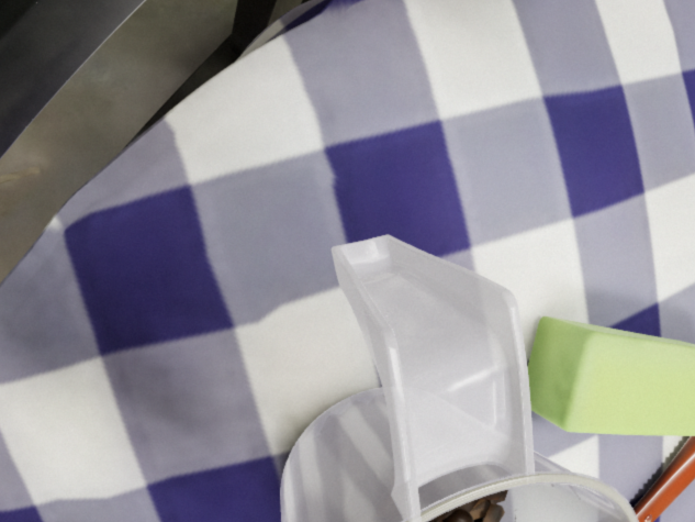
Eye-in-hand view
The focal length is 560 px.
closer to viewer pixel x=130, y=47 vs the green bottle at x=578, y=381: green bottle at x=578, y=381
measured distance the green bottle at x=578, y=381 to pixel x=570, y=55 (millimetres): 113
pixel x=62, y=481 observed depth (millimetres): 155
pixel x=275, y=280–pixel x=327, y=199 distance (millimetres): 29
range to pixel x=570, y=55 (millimetres): 186
